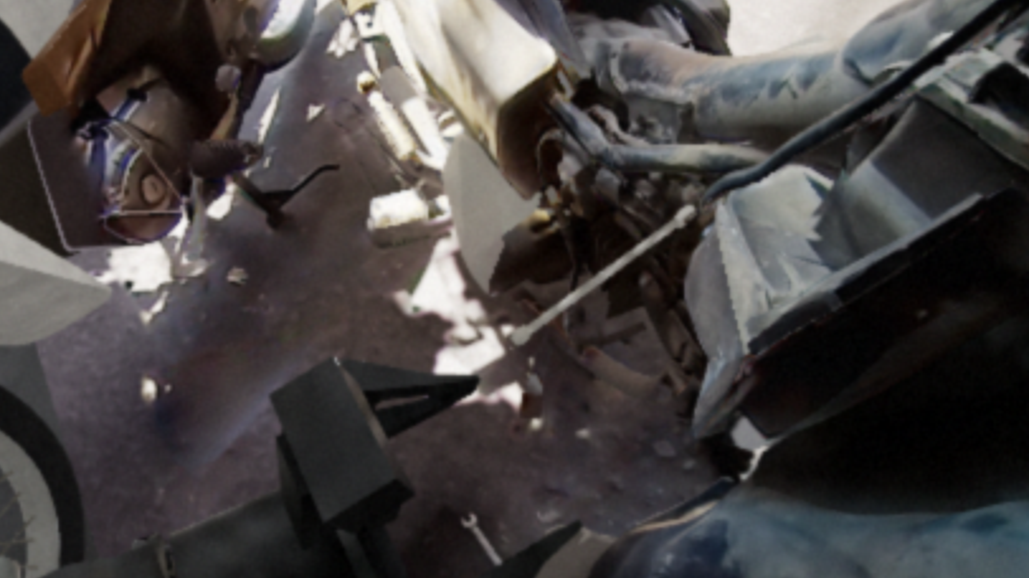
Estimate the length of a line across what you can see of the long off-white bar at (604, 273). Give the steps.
Physical size ≈ 15.3 cm
Edges: (512, 342), (694, 208)
Apparent size = √((694 - 512)² + (342 - 208)²) = 226 px
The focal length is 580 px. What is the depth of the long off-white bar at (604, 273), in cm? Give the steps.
Depth = focal length · physical size / apparent size = 580 · 15.3 / 226 = 39.3 cm
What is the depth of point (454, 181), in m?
0.604
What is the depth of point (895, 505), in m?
0.227
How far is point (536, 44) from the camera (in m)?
0.450
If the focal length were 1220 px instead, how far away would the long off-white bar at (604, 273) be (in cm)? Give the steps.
Depth = focal length · physical size / apparent size = 1220 · 15.3 / 226 = 82.6 cm
